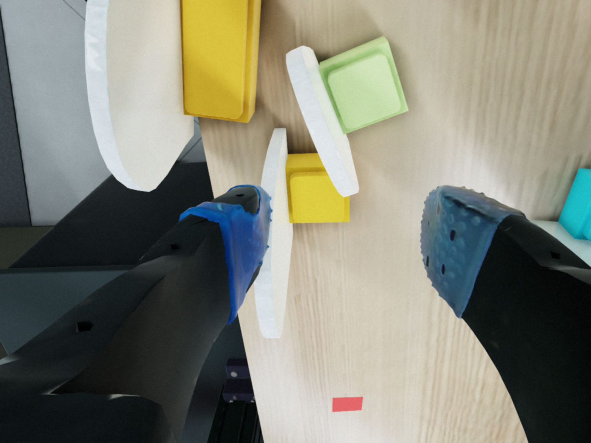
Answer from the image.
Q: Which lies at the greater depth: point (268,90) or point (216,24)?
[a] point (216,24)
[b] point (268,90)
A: [b] point (268,90)
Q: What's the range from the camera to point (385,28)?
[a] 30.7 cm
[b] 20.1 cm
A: [b] 20.1 cm
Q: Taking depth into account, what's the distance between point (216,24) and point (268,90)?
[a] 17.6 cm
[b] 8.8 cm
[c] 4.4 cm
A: [c] 4.4 cm
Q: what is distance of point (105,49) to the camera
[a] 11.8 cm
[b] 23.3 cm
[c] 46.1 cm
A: [a] 11.8 cm
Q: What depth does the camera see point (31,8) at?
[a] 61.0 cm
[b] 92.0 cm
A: [b] 92.0 cm
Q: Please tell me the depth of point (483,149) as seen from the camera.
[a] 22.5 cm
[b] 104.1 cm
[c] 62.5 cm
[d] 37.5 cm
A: [a] 22.5 cm
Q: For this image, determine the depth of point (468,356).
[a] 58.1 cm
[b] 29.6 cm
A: [b] 29.6 cm
